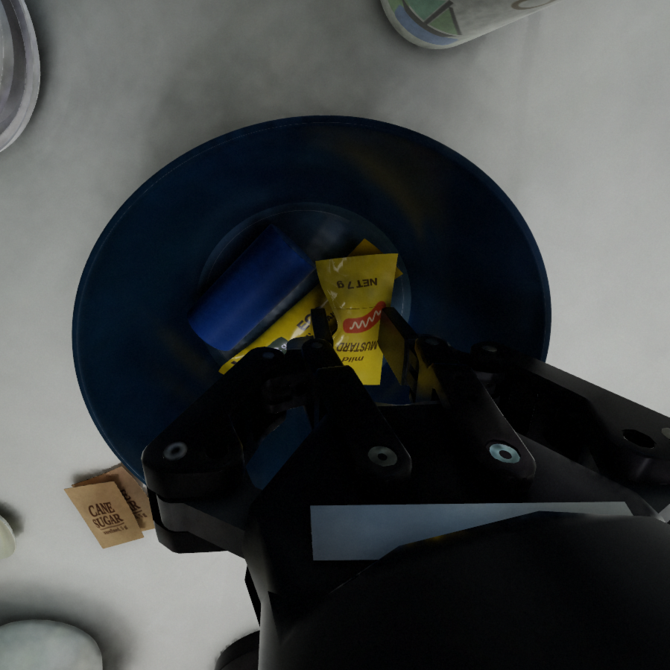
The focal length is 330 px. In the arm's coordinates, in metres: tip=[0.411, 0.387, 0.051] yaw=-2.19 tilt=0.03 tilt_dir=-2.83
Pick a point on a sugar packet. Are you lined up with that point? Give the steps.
Sugar packet: at (95, 508)
Spot straight below the gripper: (346, 317)
Error right in the picture ≈ -0.163 m
Error up in the picture ≈ -0.131 m
Picture right, in the arm's axes = (cos(yaw), sin(yaw)) = (cos(-2.19), sin(-2.19)) = (-0.580, -0.814)
Picture up, in the arm's axes = (-sin(yaw), cos(yaw)) = (0.814, -0.580)
Move = error right × picture right + error up × picture up = -0.163 × (-0.580, -0.814) + (-0.131) × (0.814, -0.580) = (-0.012, 0.209) m
New position = tip + move = (0.411, 0.387) + (-0.012, 0.209) = (0.399, 0.596) m
Length of the move = √((-0.012)² + 0.209²) = 0.209 m
Lined up (within 0.02 m)? 0.209 ≥ 0.02, so no
